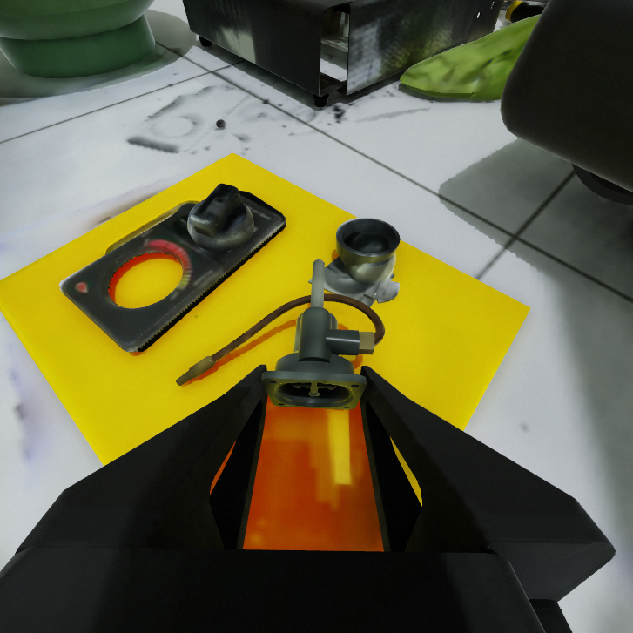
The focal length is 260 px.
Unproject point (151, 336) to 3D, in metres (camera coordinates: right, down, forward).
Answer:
(-0.088, 0.010, 0.137)

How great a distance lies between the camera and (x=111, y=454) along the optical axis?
116 millimetres

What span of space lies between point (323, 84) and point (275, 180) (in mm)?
159

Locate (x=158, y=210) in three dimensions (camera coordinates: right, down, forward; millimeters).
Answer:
(-120, -80, 196)

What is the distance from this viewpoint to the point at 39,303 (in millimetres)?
153

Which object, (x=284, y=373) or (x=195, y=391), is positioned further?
(x=195, y=391)

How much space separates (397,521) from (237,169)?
9.99 inches

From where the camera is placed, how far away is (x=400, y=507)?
0.084 metres

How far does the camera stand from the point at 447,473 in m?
0.049

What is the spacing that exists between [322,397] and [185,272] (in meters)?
0.109

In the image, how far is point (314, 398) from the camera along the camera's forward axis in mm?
122

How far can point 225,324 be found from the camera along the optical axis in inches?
5.91

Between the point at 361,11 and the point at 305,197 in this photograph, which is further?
the point at 361,11

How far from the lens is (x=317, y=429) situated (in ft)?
0.407

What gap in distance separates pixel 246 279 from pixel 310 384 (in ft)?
0.283

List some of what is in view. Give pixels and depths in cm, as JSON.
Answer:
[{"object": "black control knob", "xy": [222, 233], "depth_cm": 15.5}, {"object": "dark round metallic cup", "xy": [366, 256], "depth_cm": 15.0}, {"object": "black control panel", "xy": [131, 333], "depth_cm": 13.5}, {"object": "grey gas valve", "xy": [336, 376], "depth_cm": 9.3}]

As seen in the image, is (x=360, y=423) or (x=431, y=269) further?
(x=431, y=269)

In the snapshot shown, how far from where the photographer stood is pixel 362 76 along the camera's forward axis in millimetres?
284
